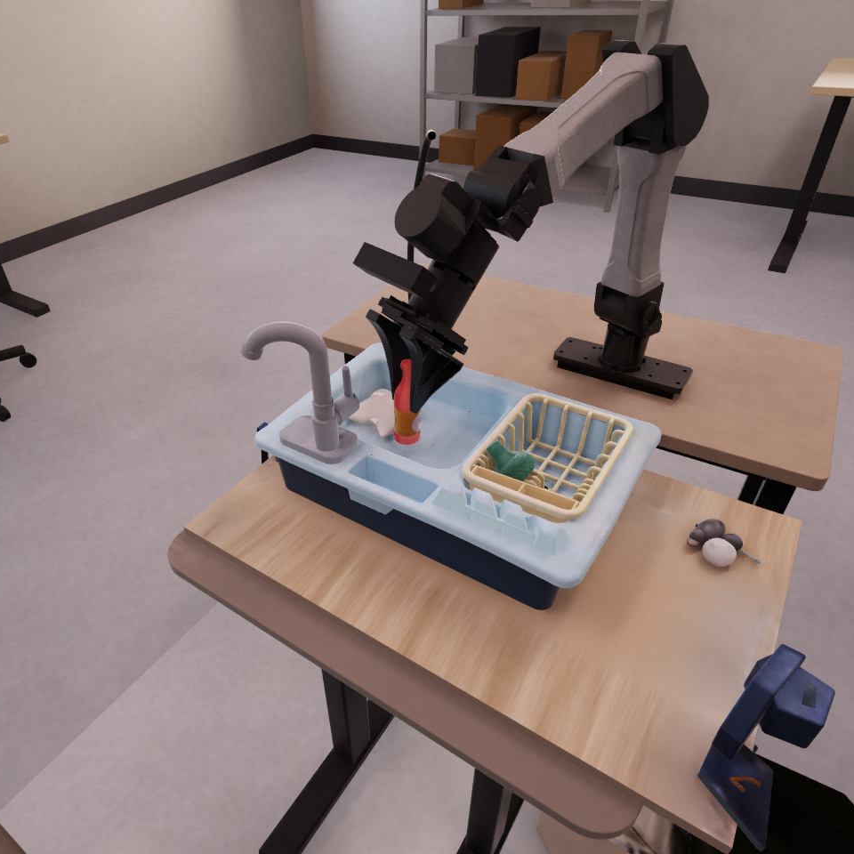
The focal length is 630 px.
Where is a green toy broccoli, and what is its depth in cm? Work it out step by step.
Pixel: (510, 465)
Edge pixels: (488, 452), (532, 470)
Apparent size = sqrt((532 - 488)^2 + (470 - 452)^2) = 48 px
Actual size: about 5.0 cm
Depth = focal length * actual size / apparent size = 630 * 5.0 / 48 = 65.6 cm
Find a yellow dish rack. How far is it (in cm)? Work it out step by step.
Pixel: (525, 490)
Edge pixels: (491, 433), (606, 477)
Apparent size = sqrt((606 - 491)^2 + (477 - 433)^2) = 123 px
Actual size: about 13.1 cm
Depth = focal length * actual size / apparent size = 630 * 13.1 / 123 = 67.1 cm
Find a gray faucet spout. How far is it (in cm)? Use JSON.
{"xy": [295, 334], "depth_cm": 61.7}
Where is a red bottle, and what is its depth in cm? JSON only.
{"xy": [409, 431], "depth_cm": 75.5}
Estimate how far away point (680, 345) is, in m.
1.071
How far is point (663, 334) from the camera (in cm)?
110.5
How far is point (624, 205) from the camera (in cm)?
82.2
